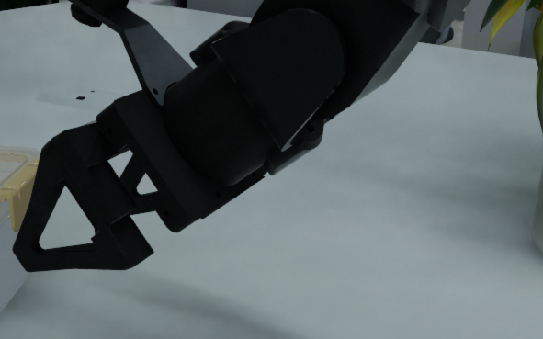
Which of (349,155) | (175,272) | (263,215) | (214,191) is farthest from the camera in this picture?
(349,155)

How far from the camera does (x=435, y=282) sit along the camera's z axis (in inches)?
23.67

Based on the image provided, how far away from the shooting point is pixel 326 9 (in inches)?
15.24

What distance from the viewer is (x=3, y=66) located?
1.140 m

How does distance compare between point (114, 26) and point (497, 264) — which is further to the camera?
point (497, 264)

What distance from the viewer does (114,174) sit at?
1.400 feet

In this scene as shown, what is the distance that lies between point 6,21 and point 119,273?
0.945 metres

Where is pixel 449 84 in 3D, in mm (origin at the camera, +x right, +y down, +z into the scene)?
(220, -106, 1157)

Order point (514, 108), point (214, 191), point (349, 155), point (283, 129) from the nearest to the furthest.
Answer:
point (283, 129) < point (214, 191) < point (349, 155) < point (514, 108)

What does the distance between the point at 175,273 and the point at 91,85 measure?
516 millimetres

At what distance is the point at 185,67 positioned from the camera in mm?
472

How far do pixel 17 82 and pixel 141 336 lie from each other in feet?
2.041

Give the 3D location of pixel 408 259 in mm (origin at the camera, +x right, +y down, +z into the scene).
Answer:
(93, 61, 634)

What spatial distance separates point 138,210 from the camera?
54.0 cm

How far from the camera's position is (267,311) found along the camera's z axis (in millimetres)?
552

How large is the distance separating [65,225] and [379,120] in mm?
415

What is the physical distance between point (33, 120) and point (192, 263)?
1.219 feet

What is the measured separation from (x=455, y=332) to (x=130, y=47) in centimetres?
24.8

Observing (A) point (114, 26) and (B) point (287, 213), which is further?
(B) point (287, 213)

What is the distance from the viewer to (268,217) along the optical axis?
698 millimetres

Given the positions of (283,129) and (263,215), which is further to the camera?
(263,215)

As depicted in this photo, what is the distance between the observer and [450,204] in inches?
29.22

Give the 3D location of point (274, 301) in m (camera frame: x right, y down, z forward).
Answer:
(0.002, 0.080, 0.565)
